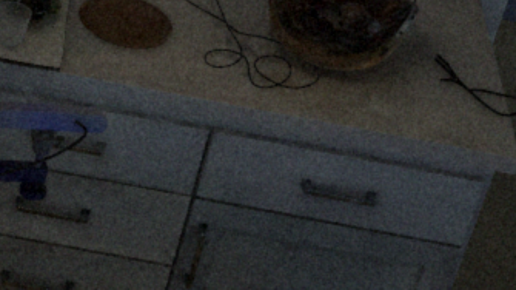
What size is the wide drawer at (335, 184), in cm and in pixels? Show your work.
True span ≈ 54.8 cm
Edge pixels: (203, 160), (474, 211)
Span in pixels = √((474 − 203)² + (211 − 160)²) = 276 px
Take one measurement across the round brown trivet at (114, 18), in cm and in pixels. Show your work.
True span ≈ 19.0 cm
Edge pixels: (80, 10), (172, 33)
Span in pixels = √((172 − 80)² + (33 − 10)²) = 95 px
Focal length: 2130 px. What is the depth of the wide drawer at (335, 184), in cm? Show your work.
Distance = focal length × true span / span in pixels = 2130 × 54.8 / 276 = 422.9 cm
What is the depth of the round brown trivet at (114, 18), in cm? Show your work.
Distance = focal length × true span / span in pixels = 2130 × 19.0 / 95 = 426.0 cm
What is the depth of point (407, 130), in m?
4.128
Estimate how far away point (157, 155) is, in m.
4.168
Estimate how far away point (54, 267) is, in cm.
431.6
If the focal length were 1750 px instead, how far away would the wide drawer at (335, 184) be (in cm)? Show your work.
Distance = focal length × true span / span in pixels = 1750 × 54.8 / 276 = 347.5 cm
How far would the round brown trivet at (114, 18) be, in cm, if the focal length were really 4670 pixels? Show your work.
Distance = focal length × true span / span in pixels = 4670 × 19.0 / 95 = 934.0 cm
